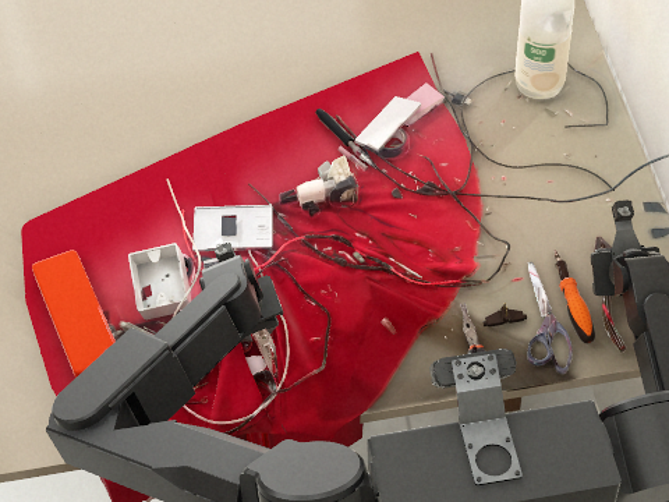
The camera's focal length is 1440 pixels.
The camera is separated from the white adapter located at x=304, y=190 by 2.36m.
Looking through the camera, point x=358, y=195 is about 2.37m away.
Relative to the camera, the flat white box located at x=385, y=124 sits at a depth of 2.43m.
In camera coordinates, point x=558, y=275 has a depth of 2.26m.
Seen from the camera, the white plastic cover plate located at x=250, y=215 lies at a depth of 2.33m.
